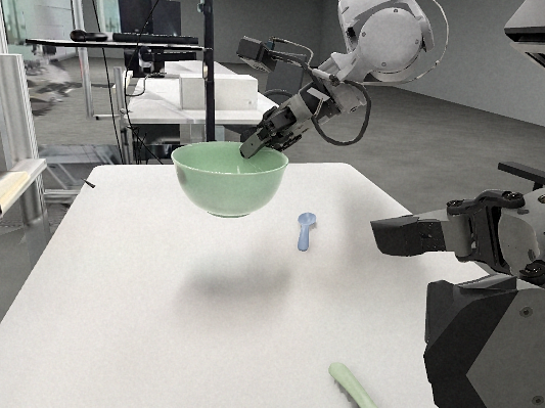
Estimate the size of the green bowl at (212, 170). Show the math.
Real span ≈ 12.9 cm
Opposite edges: (177, 179), (281, 179)
Apparent span = 281 - 177 = 104 px
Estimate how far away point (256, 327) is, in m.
0.588
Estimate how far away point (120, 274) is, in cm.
69.3
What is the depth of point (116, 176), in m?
1.132
